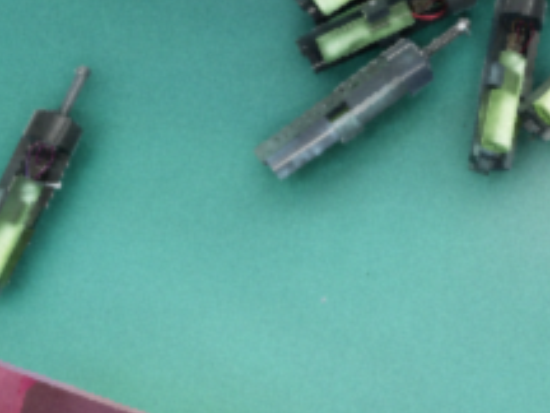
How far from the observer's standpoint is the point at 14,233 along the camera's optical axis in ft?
1.749

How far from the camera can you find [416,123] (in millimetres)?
524

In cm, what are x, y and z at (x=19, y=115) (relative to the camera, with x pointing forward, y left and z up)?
(57.6, 13.7, 5.0)

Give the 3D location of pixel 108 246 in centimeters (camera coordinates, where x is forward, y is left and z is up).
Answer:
(54.0, 8.3, -1.9)

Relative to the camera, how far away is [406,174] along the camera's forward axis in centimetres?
51.7

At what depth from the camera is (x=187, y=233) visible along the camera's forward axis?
53.3 centimetres

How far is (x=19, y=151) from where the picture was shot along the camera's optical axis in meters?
0.543

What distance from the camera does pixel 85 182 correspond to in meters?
0.554

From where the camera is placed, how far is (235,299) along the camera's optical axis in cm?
51.6

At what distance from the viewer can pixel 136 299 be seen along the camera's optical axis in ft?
1.731

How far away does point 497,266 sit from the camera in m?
0.492
